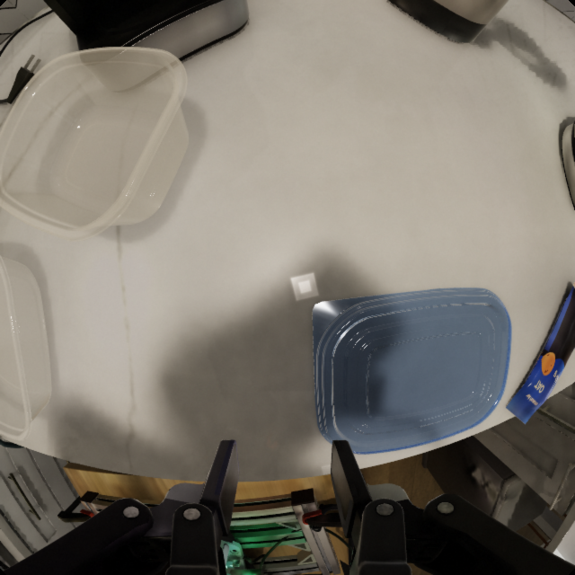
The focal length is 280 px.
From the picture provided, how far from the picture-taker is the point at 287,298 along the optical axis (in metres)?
0.167

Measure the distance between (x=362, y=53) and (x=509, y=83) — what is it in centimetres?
16.3

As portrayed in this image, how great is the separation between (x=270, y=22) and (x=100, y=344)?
29.0cm

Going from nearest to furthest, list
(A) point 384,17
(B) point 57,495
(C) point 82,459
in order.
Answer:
(A) point 384,17 < (C) point 82,459 < (B) point 57,495

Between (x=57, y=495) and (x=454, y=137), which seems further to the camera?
(x=57, y=495)

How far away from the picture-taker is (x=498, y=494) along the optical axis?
20.15 inches

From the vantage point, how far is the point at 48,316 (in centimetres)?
16.8

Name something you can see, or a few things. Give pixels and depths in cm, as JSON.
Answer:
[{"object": "blue lunch box lid", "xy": [401, 358], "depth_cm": 16.6}, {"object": "blue small packet", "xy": [552, 364], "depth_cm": 15.9}, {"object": "clear rectangular lunch box", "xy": [57, 145], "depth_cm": 14.9}]

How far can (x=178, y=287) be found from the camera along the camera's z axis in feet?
0.547

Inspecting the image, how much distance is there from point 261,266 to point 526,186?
232mm

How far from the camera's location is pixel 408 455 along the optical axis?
0.570 ft

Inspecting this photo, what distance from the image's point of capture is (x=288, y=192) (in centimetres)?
16.4

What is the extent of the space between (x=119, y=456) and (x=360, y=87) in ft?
1.144

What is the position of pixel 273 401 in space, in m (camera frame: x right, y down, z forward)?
(-0.009, 0.074, 0.171)

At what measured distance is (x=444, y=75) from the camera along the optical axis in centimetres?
15.8

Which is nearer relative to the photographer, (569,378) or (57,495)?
(569,378)

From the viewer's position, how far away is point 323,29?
156mm

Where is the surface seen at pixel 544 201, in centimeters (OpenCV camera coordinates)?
(23.0, -7.7, 16.3)
